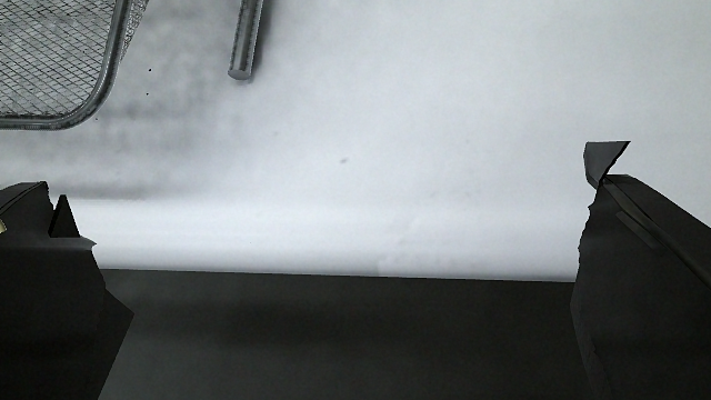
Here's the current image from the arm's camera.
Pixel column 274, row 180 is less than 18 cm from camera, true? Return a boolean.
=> false
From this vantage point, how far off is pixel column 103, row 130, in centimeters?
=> 28.7 cm
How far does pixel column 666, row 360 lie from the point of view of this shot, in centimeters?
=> 6.9 cm
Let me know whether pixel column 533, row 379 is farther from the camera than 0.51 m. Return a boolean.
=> true
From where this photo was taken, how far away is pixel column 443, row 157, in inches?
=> 9.8 in
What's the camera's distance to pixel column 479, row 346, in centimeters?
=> 97.2 cm
